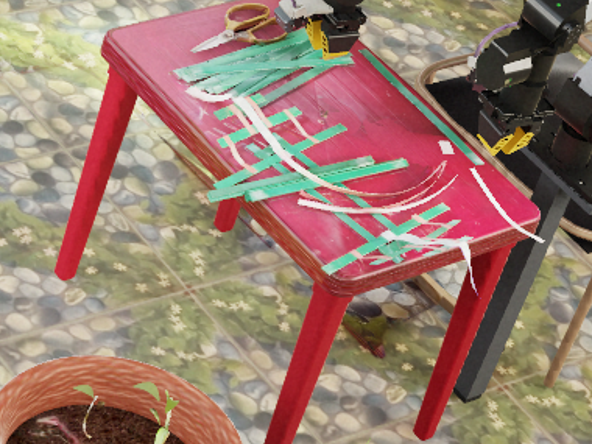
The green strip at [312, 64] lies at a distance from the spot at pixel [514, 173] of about 0.5 meters.
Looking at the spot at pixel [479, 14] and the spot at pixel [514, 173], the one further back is the spot at pixel [479, 14].
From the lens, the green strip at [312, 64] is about 3.7 meters away.
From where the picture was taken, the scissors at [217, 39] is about 3.7 meters away.
